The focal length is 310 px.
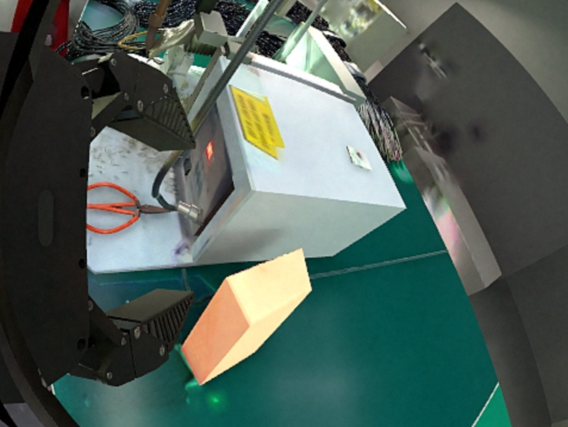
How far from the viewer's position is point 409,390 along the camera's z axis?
440mm

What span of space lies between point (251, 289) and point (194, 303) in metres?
0.112

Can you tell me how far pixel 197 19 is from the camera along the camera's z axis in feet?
1.069

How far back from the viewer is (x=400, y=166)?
88.2 centimetres

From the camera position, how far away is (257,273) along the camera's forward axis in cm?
26.7

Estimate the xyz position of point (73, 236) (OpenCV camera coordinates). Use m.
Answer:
(-0.056, 0.005, 0.069)

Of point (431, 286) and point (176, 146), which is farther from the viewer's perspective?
point (431, 286)

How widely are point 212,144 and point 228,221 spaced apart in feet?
0.334

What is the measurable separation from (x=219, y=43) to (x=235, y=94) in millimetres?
92

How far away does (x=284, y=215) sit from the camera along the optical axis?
30.0cm

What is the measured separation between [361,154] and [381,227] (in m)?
0.304

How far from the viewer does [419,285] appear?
0.616 m

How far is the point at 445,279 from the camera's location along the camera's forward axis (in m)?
0.702

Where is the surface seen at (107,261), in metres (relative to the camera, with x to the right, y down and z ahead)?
(-0.186, 0.048, 0.287)

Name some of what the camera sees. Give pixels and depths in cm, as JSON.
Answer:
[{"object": "small carton", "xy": [281, 282], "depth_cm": 27.6}, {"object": "orange handled shears", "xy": [154, 210], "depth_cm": 34.1}, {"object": "soldering iron station", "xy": [208, 32], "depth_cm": 30.9}]

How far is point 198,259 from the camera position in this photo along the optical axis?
0.339 meters

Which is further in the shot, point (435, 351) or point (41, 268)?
point (435, 351)

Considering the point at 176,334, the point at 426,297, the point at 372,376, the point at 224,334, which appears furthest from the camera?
the point at 426,297
